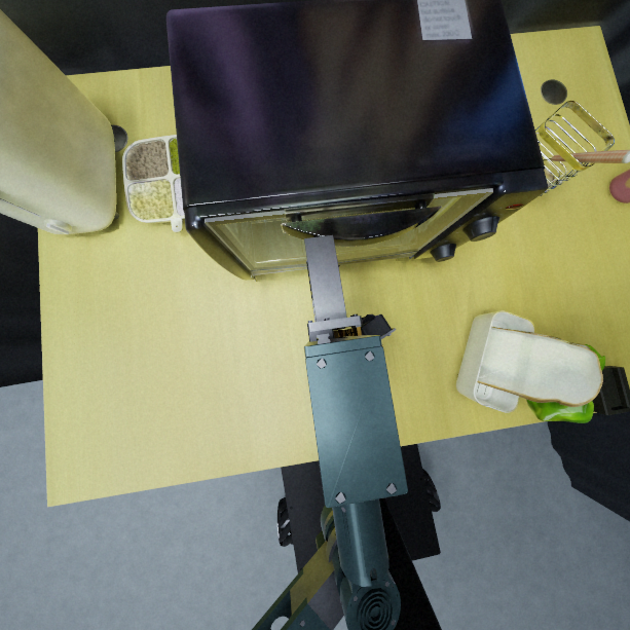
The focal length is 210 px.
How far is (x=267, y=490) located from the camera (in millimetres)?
1048

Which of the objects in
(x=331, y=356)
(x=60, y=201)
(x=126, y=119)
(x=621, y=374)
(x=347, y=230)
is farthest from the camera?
(x=126, y=119)

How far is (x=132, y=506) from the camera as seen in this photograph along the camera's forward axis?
3.426 ft

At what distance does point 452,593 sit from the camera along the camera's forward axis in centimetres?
100.2

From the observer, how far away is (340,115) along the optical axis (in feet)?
0.639

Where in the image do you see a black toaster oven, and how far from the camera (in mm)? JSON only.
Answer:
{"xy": [398, 140], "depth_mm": 193}

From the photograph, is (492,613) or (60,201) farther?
(492,613)

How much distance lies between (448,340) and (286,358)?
0.303 m

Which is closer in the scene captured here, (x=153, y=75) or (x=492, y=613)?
(x=153, y=75)

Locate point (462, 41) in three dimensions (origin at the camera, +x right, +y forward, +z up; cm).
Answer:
(14.9, 20.4, 27.3)

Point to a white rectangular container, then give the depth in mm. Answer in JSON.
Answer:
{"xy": [502, 402], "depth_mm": 343}

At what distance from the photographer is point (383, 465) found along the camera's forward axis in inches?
4.21

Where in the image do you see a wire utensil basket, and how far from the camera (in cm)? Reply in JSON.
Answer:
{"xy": [562, 152], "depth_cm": 30.9}

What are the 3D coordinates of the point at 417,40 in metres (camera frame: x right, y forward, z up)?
(0.103, 0.203, 0.272)

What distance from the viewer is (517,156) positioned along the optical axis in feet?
0.631

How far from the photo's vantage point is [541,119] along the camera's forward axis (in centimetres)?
42.1

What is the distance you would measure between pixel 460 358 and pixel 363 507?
330mm

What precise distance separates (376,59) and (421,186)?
136 millimetres

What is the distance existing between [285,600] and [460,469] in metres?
1.280

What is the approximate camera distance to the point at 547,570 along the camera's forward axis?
100.9 centimetres
